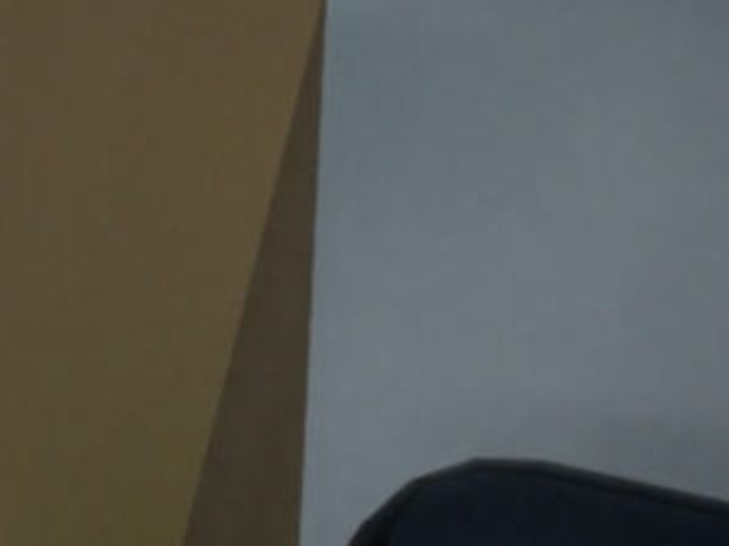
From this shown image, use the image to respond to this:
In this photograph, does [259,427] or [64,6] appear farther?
[259,427]

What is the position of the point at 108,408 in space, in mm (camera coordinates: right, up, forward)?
(-37, -20, 712)

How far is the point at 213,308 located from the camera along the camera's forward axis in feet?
2.356

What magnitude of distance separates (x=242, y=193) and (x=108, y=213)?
0.020 m

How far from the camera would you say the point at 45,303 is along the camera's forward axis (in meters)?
0.718

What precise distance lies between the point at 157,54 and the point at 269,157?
2.4 cm

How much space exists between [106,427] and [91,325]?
0.016 metres

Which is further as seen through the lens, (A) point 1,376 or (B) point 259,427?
(B) point 259,427

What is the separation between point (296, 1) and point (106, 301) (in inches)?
2.21

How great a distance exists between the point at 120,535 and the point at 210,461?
0.023 meters

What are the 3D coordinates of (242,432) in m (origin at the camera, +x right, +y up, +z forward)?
(-0.019, -0.025, 0.769)

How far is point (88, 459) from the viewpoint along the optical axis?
0.709 m

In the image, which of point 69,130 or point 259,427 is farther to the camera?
point 259,427

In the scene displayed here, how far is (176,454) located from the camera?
0.709 meters

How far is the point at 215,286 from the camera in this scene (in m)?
0.719

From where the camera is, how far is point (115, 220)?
0.723 m

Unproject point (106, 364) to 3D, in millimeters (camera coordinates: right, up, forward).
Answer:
(-37, -13, 714)

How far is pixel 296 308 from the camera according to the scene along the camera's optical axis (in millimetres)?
824

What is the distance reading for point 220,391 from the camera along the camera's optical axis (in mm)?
713

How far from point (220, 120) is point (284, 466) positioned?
16.1 cm

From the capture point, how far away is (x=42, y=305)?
28.25 inches
